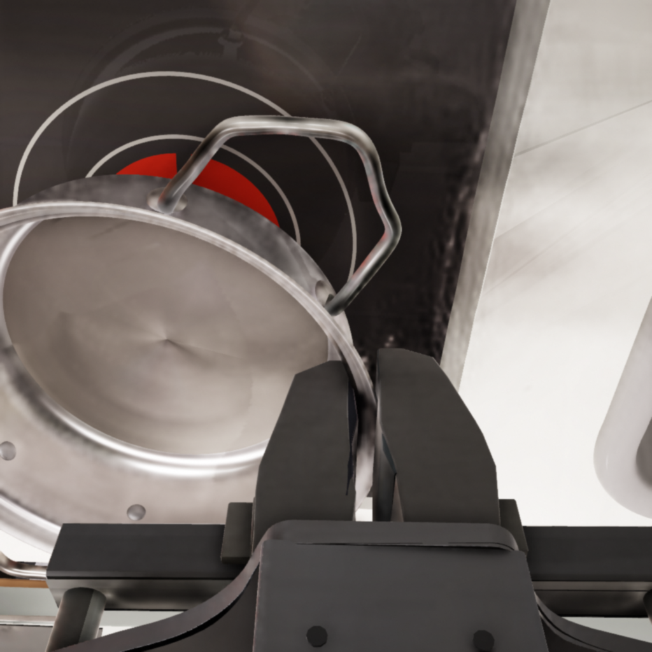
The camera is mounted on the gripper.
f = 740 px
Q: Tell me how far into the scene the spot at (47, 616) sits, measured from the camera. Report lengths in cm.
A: 35.5 centimetres.
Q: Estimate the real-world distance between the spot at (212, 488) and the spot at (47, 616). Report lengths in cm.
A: 22.1 centimetres.
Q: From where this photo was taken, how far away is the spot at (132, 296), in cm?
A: 16.2 centimetres.
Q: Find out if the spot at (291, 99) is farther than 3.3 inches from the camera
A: Yes.
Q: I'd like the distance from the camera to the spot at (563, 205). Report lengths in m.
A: 0.192 metres.
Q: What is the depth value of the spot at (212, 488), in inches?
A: 7.4 inches.
